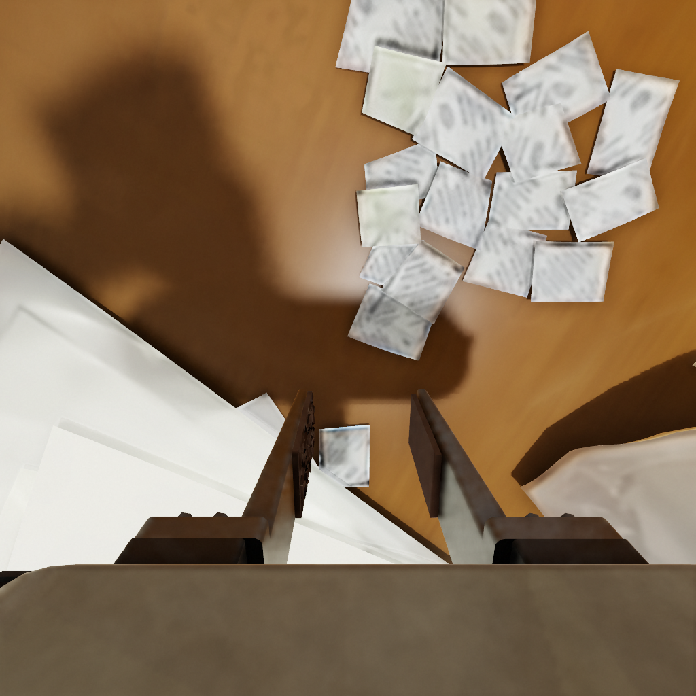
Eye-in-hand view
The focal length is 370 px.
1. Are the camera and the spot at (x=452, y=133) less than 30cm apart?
Yes.
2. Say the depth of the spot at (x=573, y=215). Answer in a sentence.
The camera sees the spot at (x=573, y=215) at a depth of 17.3cm.
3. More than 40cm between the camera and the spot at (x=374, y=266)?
No.
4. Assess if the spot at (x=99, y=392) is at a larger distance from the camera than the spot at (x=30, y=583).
Yes.
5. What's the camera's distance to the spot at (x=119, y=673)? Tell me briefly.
The spot at (x=119, y=673) sits 4.8cm from the camera.
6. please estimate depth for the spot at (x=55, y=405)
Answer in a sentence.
From the look of it, the spot at (x=55, y=405) is 19.4cm from the camera.
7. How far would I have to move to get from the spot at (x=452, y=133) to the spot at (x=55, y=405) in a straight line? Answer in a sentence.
distance from the spot at (x=452, y=133) to the spot at (x=55, y=405) is roughly 23.9cm
